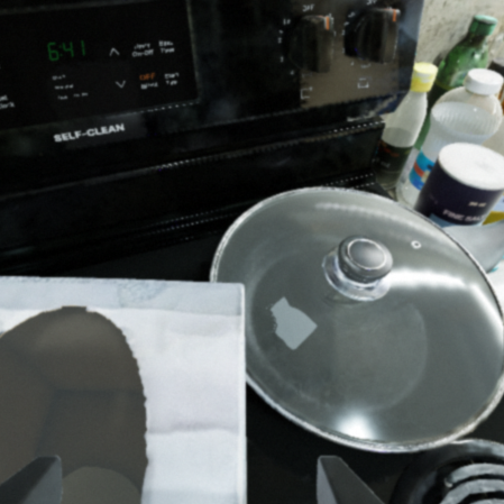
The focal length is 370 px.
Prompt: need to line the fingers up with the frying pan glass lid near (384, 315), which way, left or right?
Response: right

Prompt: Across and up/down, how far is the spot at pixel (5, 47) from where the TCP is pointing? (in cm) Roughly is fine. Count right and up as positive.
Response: -18, 16

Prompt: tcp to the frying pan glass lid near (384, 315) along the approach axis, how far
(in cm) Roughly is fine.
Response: 22

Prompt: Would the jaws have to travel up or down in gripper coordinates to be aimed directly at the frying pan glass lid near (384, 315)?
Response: down

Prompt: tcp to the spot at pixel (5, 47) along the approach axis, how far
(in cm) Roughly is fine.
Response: 25

